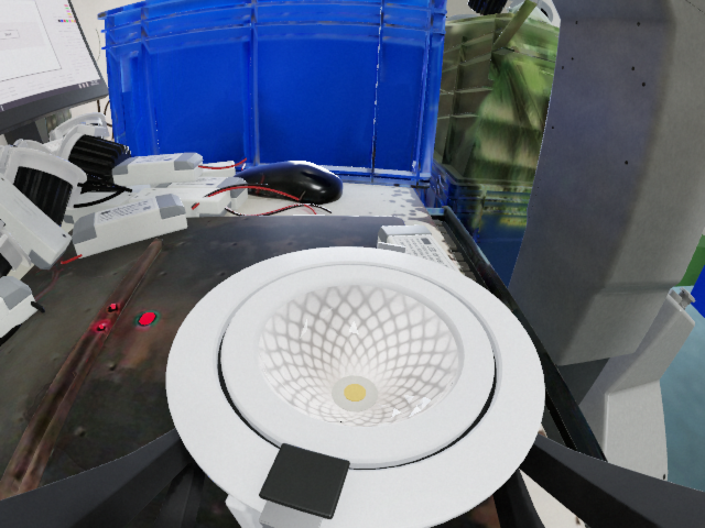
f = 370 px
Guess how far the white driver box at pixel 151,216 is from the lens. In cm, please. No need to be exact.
About 24 cm.
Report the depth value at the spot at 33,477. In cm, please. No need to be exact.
The camera is 8 cm from the spot at 33,477.
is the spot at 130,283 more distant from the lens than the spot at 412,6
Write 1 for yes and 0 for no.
0
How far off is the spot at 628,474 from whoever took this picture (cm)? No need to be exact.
Estimated at 5 cm.
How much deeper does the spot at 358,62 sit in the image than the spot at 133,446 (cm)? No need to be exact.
About 22 cm.
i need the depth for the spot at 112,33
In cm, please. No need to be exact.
The camera is 31 cm from the spot at 112,33.
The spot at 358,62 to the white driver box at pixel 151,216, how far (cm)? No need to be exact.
That's roughly 25 cm.
